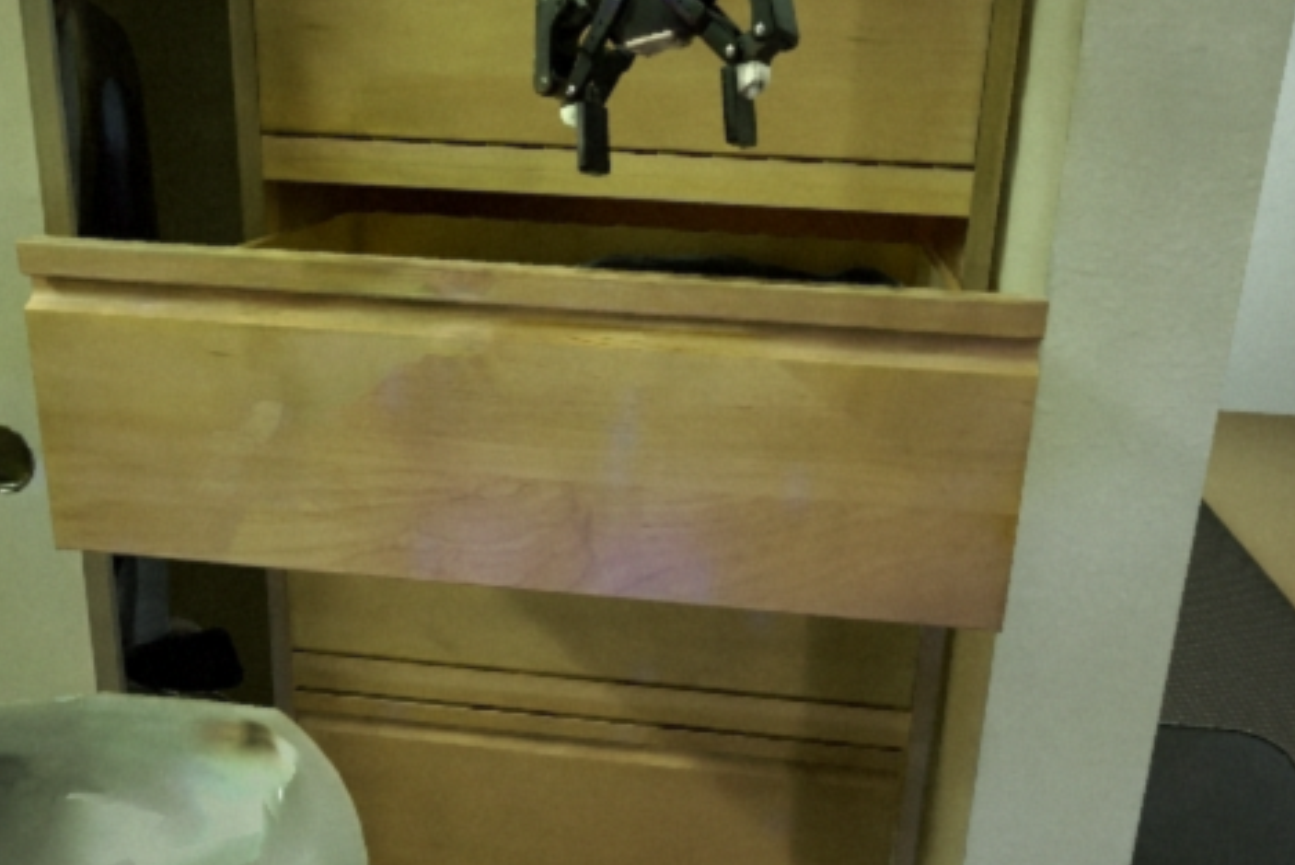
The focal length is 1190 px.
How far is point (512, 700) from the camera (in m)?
1.174
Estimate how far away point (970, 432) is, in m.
0.685
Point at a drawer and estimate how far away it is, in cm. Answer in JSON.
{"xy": [741, 415], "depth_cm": 69.8}
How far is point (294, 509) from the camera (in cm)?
75.2
